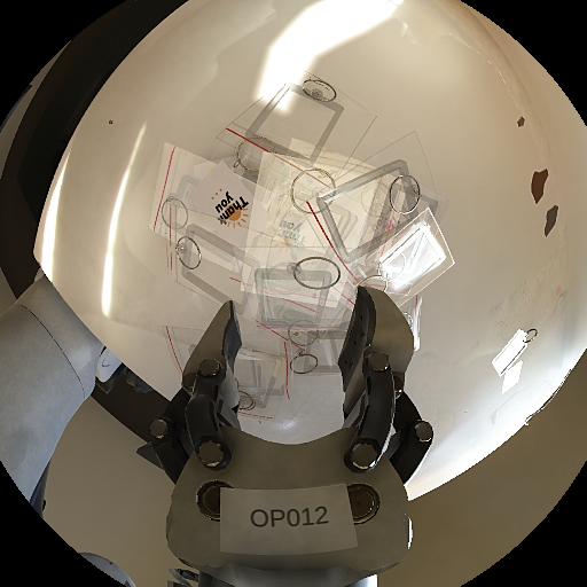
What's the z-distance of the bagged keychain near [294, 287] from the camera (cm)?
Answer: Maybe 13.7 cm.
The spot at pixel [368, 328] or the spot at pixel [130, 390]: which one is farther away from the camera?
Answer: That would be the spot at pixel [130, 390].
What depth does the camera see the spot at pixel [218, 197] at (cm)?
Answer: Roughly 13.6 cm from the viewpoint.
